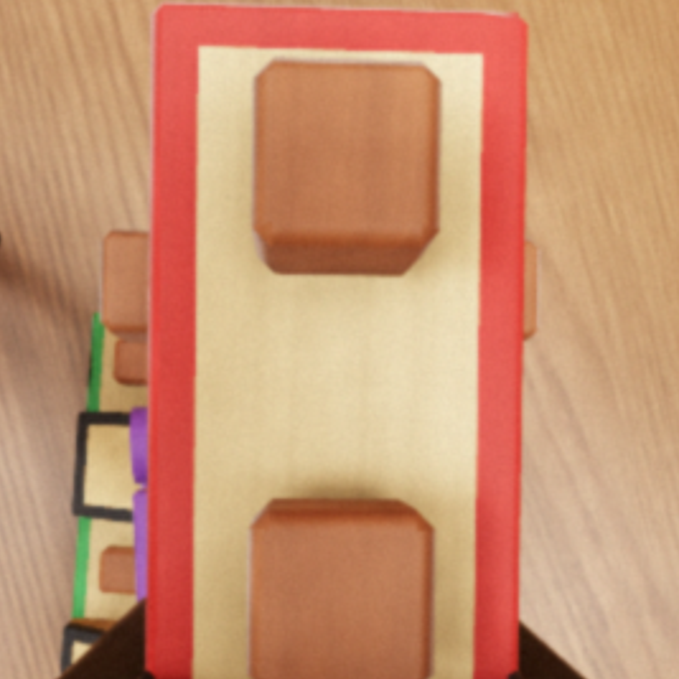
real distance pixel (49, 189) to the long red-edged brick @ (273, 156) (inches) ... 9.9
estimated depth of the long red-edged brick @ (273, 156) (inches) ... 2.4
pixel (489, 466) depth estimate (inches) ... 2.8
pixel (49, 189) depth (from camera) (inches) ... 11.5
